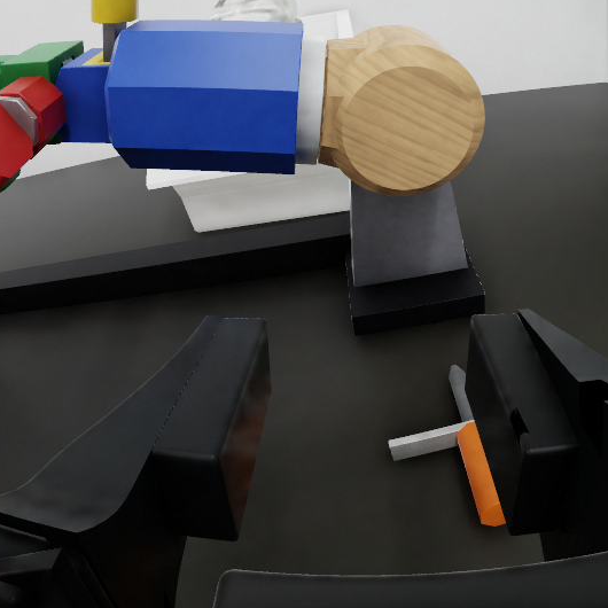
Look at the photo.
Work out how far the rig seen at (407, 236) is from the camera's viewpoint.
26.7 cm
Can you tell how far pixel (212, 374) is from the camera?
9.2 cm
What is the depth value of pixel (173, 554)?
7.8 cm
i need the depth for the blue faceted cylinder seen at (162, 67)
16.0 cm
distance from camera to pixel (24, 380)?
30.5 cm
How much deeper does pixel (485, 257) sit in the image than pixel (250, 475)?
21.4 cm
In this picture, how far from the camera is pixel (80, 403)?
28.2 cm
